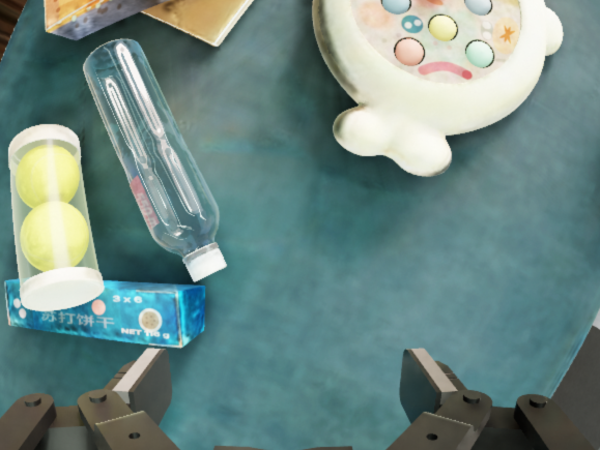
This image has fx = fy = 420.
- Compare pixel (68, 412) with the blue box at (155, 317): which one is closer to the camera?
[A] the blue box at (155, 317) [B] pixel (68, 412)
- B
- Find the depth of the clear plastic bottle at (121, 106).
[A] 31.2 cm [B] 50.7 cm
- A
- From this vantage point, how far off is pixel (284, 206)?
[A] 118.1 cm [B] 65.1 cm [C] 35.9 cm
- C
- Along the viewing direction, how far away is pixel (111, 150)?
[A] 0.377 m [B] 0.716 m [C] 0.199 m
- A
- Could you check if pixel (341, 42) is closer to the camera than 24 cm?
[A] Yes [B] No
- B
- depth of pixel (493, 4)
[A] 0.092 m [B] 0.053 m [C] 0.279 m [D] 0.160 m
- C
